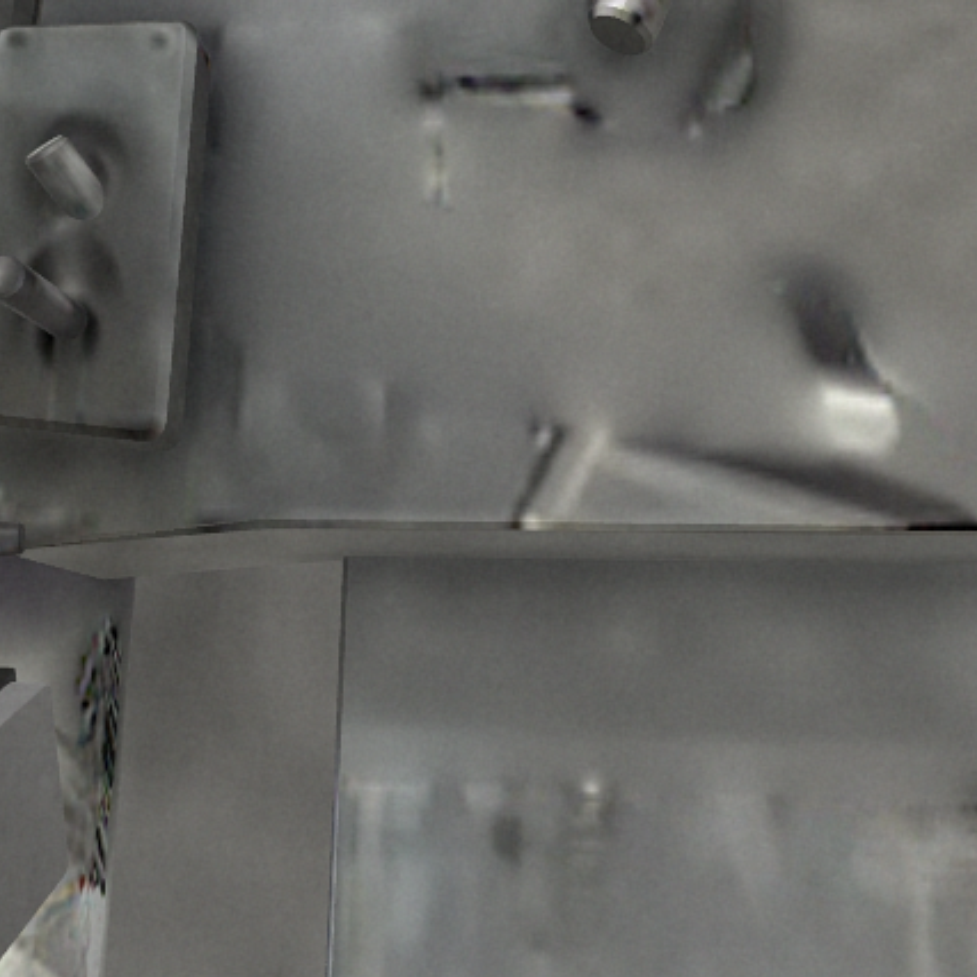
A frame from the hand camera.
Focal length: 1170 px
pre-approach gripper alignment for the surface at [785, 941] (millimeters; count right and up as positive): [40, -83]
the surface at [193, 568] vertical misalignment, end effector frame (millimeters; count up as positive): -20
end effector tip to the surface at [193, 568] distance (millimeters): 154
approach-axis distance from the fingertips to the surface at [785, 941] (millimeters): 103
